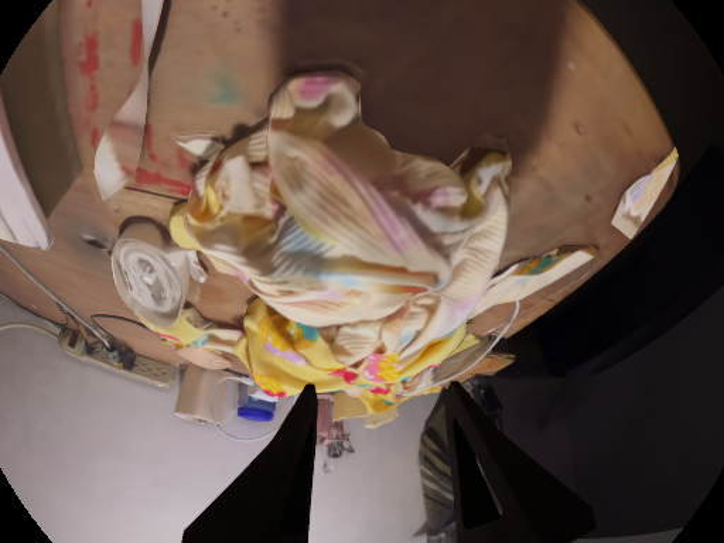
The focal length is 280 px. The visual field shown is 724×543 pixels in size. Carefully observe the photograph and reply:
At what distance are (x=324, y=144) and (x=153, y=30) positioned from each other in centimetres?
9.9

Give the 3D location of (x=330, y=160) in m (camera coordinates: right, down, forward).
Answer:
(-0.012, -0.041, 0.099)

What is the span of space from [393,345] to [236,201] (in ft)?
0.467

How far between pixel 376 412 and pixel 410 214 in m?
0.355

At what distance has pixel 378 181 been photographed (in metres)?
0.106

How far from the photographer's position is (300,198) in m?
0.108

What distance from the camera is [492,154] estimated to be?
0.409ft

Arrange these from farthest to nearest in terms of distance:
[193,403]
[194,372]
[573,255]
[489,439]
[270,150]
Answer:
1. [194,372]
2. [193,403]
3. [573,255]
4. [270,150]
5. [489,439]

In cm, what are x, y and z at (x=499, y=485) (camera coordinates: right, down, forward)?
(3.8, 5.9, 5.6)

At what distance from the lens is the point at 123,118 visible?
9.0cm

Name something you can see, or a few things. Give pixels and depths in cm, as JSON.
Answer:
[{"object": "white elastic roll", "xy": [143, 259], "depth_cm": 16.3}, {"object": "beige power strip", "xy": [154, 372], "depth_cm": 38.4}, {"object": "pinkish-white strip", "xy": [119, 166], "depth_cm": 11.5}, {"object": "dark plug", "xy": [92, 341], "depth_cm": 33.0}, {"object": "cream offcut", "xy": [639, 204], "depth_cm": 14.7}]

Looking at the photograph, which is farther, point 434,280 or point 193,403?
point 193,403

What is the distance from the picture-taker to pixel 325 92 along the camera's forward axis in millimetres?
103

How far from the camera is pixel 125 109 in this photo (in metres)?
0.086

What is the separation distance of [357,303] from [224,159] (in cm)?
10.3

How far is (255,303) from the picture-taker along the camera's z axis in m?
0.233

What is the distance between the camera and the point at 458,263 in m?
0.155

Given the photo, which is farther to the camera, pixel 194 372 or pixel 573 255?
pixel 194 372
